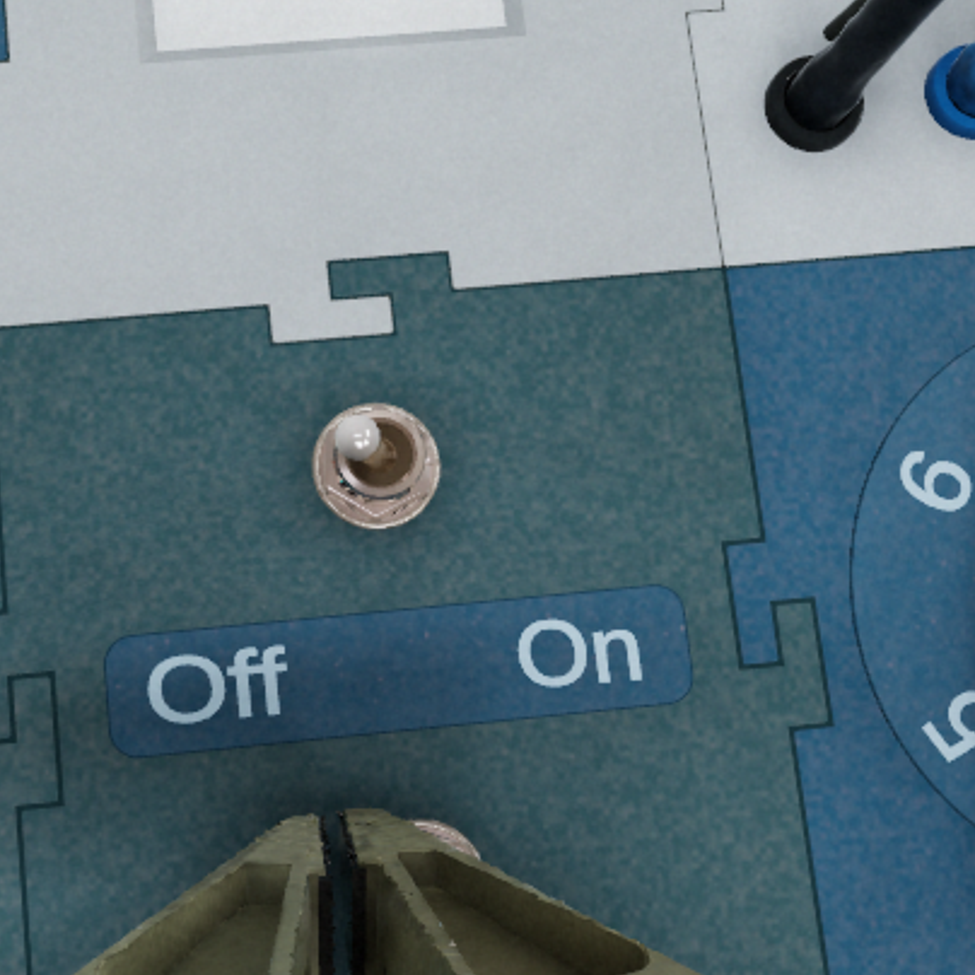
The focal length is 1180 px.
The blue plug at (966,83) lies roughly five inches from the fingertips.
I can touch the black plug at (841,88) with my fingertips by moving three inches to the right, three inches up and two inches forward.
